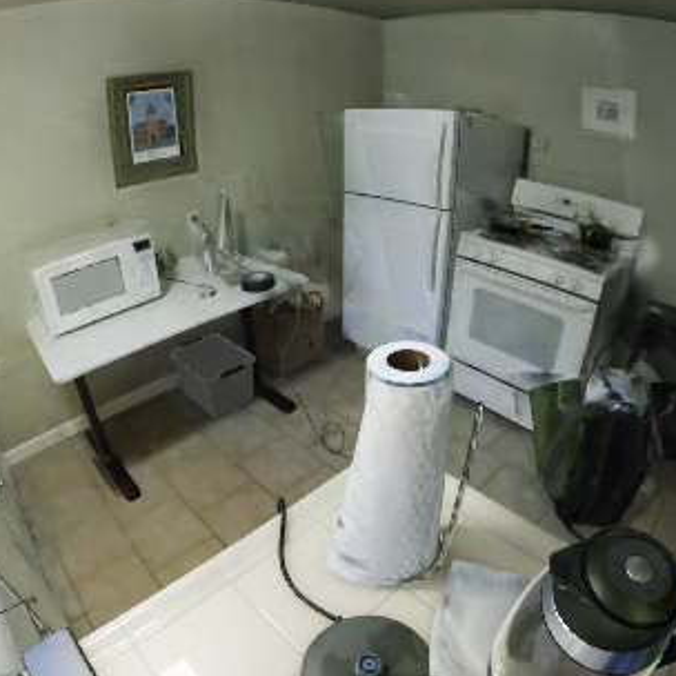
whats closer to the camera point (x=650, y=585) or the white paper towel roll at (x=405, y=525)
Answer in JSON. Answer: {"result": "point (x=650, y=585)"}
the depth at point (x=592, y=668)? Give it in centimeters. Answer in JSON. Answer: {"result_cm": 23.9}
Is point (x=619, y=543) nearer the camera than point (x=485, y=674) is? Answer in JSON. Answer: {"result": true}
